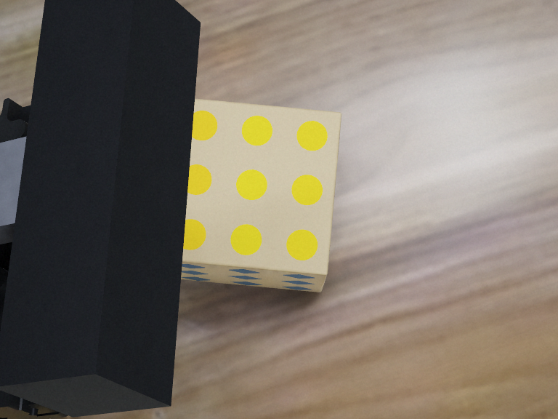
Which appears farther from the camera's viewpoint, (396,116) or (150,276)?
(396,116)

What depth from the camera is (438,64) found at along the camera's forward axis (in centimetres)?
49.1

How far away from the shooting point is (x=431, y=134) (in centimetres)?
48.6

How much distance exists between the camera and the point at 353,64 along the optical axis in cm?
49.1

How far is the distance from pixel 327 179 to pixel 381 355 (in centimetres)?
8.2

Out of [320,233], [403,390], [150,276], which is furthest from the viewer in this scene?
[403,390]

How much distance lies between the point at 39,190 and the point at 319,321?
0.226 meters

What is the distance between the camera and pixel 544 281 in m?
0.477

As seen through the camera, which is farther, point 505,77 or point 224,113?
point 505,77

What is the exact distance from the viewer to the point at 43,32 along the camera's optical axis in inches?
11.03

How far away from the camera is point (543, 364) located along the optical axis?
47.1cm

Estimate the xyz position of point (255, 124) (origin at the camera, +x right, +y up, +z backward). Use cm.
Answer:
(-0.8, 2.9, -42.9)

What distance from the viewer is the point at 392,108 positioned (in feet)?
1.600

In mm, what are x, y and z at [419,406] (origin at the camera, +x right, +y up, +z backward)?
(52, -73, -469)

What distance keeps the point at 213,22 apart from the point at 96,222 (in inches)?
9.99

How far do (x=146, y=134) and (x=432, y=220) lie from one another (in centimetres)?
23.3

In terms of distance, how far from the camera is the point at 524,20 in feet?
1.620

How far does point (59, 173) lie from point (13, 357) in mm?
39

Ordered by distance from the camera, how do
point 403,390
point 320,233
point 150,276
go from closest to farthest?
point 150,276 < point 320,233 < point 403,390

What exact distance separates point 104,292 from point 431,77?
0.271 m

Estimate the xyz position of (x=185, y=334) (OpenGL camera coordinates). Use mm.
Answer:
(-35, -47, -473)

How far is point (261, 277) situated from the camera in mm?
444
